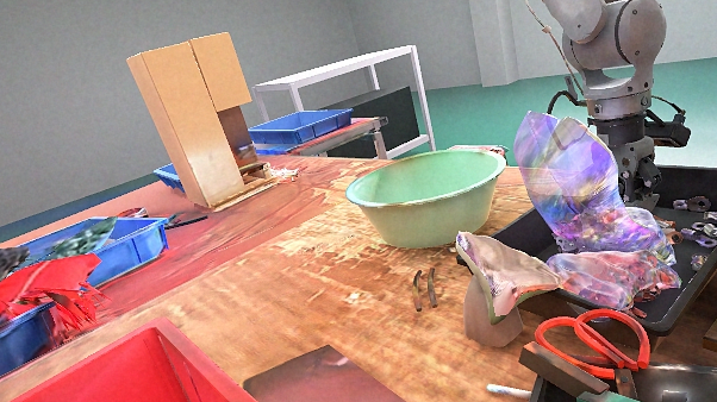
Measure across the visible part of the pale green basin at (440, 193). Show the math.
True size ~ 21.4 cm
Edge pixels: (365, 215), (496, 183)
Size in pixels = sqrt((496 - 365)**2 + (215 - 183)**2) = 135 px
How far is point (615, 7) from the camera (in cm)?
55.4
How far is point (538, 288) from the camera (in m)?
0.461
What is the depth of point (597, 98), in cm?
59.4
